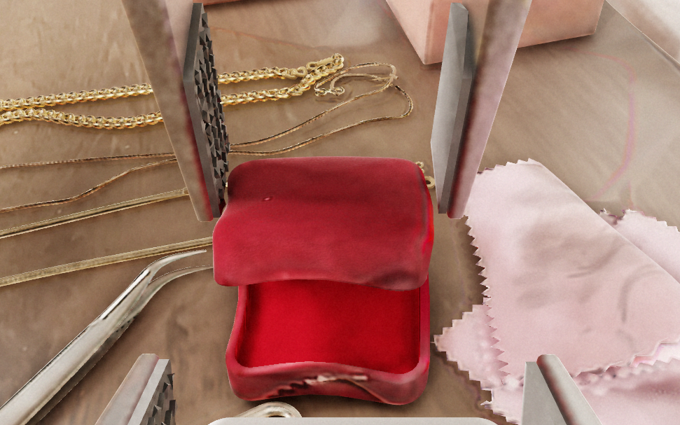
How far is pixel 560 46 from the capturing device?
312mm

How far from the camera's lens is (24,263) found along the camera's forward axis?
0.779ft

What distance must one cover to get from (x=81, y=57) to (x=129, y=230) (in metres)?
0.10

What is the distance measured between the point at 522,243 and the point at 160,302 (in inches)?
4.26

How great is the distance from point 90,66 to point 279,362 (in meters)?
0.16

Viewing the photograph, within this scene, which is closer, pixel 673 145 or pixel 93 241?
pixel 93 241

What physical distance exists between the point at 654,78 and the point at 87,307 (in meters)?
0.22

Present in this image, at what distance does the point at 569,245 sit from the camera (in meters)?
0.23

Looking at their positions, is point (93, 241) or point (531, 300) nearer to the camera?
point (531, 300)

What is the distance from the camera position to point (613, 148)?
27.2 centimetres

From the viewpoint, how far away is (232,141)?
0.27 meters

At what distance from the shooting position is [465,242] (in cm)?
24.3

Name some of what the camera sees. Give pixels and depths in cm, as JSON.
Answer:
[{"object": "curved silver tweezers", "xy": [60, 367], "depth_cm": 20.6}, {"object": "folded pink cloth", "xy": [585, 292], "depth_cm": 21.7}, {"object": "flat gold snake necklace", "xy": [180, 248], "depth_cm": 23.9}, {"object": "thin gold necklace", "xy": [384, 85], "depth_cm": 28.6}, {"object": "red velvet box", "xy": [343, 318], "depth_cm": 20.9}]

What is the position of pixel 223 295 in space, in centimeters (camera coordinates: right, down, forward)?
(-3.4, 2.4, 22.9)

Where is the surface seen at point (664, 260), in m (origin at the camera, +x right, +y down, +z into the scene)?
(0.097, 0.014, 0.233)

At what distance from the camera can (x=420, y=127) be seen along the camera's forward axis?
279 millimetres

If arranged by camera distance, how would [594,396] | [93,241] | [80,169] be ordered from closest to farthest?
[594,396] → [93,241] → [80,169]

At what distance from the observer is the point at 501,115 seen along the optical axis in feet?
0.93
